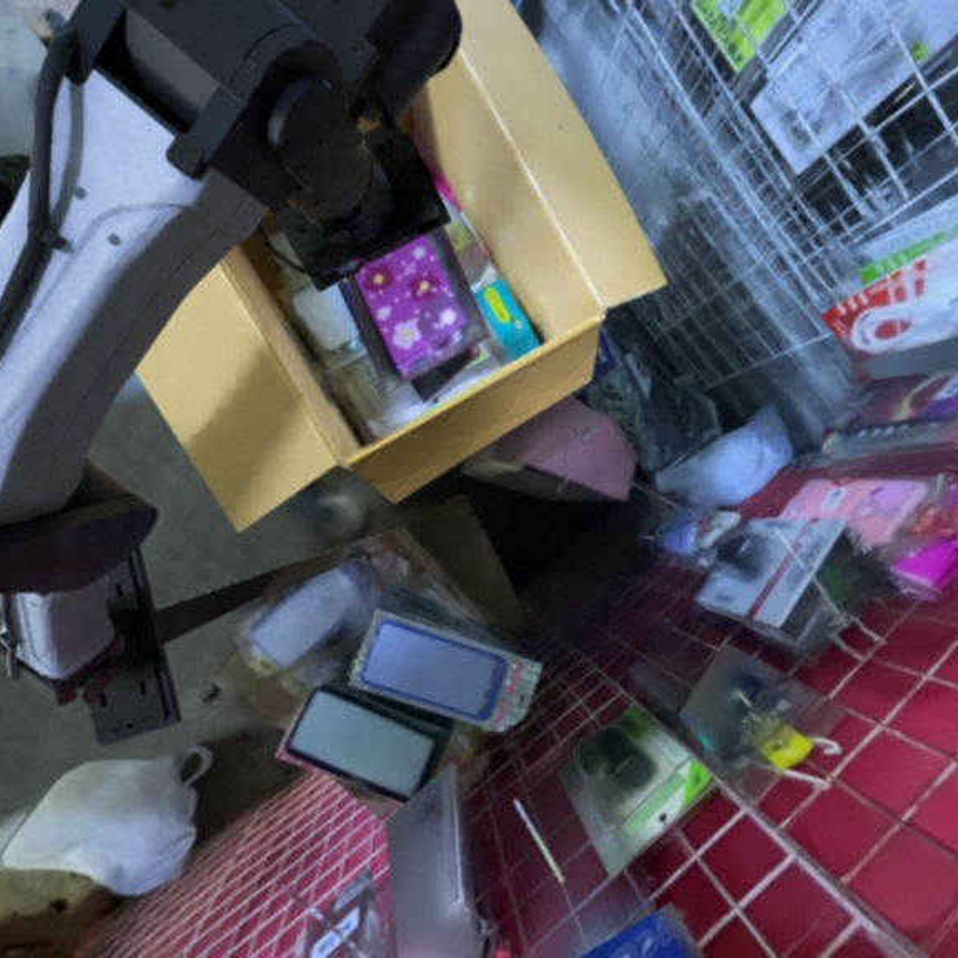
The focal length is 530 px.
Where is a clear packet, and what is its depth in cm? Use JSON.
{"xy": [757, 701], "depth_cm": 47.4}
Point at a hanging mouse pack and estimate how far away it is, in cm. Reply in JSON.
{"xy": [634, 752], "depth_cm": 52.2}
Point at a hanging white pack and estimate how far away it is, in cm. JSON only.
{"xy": [757, 581], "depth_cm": 55.2}
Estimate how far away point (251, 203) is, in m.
0.223
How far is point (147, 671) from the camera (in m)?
0.579
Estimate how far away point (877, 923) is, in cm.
30.3
